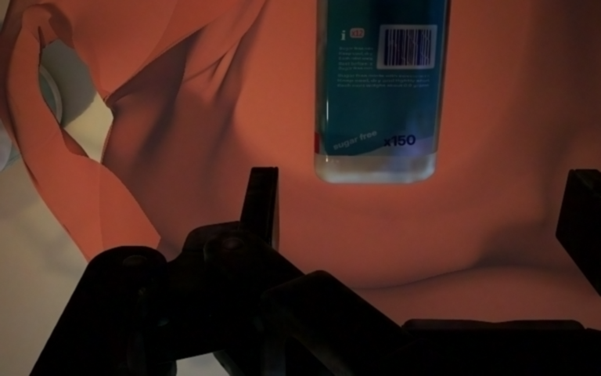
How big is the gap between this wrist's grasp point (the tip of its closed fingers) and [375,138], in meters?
0.104

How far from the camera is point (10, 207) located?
33.4 cm

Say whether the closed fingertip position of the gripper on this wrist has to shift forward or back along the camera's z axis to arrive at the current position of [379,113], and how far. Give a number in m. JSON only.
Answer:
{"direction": "forward", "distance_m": 0.098}

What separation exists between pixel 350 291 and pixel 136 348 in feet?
0.122

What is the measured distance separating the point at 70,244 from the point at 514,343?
0.976 ft

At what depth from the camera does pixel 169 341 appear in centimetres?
11.3

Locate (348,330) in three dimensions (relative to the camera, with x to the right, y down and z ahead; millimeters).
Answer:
(7, 21, 86)

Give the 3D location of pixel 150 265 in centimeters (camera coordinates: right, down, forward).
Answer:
(-2.7, 1.4, 11.0)

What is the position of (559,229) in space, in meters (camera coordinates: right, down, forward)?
(0.071, 0.011, 0.163)

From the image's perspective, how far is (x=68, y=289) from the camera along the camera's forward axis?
35.2 centimetres

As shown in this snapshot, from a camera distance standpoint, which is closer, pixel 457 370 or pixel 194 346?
pixel 457 370

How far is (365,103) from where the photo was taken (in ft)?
0.877

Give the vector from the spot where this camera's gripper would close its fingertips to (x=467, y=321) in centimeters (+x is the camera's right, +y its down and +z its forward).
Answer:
(-0.4, 2.3, -7.0)

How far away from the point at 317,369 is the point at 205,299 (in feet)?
0.082

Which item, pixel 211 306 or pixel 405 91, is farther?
pixel 405 91

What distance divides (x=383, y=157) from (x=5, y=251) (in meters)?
0.224

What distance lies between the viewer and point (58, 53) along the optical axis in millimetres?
304

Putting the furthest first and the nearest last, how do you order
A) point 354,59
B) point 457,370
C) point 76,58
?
point 76,58 → point 354,59 → point 457,370

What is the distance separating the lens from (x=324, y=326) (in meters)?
0.087

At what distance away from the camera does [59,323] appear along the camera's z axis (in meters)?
0.094

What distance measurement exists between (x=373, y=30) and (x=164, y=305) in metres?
0.181

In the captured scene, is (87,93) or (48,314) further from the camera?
(48,314)

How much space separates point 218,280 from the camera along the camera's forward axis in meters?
0.112

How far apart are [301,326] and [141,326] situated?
0.032 metres

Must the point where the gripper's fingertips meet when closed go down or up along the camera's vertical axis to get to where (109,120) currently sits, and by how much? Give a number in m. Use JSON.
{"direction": "up", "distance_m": 0.035}

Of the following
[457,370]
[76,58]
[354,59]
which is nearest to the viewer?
[457,370]

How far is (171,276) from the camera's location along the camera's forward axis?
116mm
